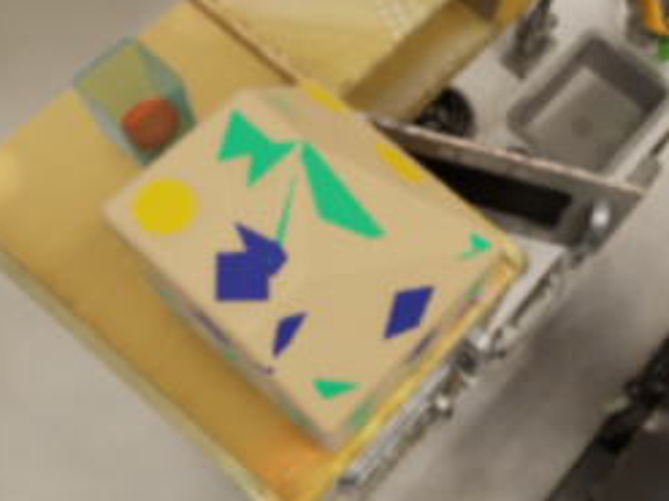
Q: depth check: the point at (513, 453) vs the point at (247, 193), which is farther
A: point at (513, 453)
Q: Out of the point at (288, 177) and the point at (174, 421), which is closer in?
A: point at (288, 177)
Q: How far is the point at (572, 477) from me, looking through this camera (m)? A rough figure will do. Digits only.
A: 1.5
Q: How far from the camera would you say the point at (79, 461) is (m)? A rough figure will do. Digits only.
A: 1.6
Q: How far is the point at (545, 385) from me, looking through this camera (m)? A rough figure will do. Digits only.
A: 1.6
